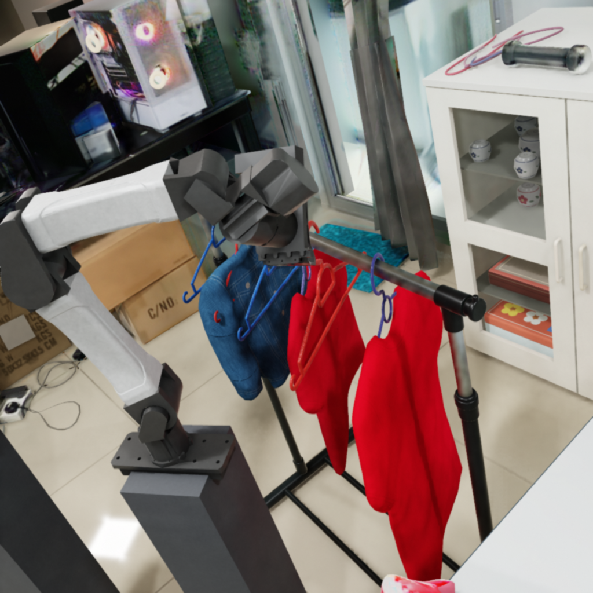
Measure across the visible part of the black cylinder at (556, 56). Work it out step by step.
Real size ≈ 21.1 cm
Opposite edges: (501, 52), (591, 60)
Size in pixels = √((591 − 501)² + (60 − 52)²) = 90 px
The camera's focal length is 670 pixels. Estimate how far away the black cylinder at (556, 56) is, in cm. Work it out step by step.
Distance = focal length × real size / size in pixels = 670 × 21.1 / 90 = 157.1 cm
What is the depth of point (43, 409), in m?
2.540
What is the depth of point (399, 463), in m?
1.059
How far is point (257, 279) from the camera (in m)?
1.380
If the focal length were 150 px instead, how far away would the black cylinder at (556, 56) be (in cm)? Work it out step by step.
Distance = focal length × real size / size in pixels = 150 × 21.1 / 90 = 35.2 cm
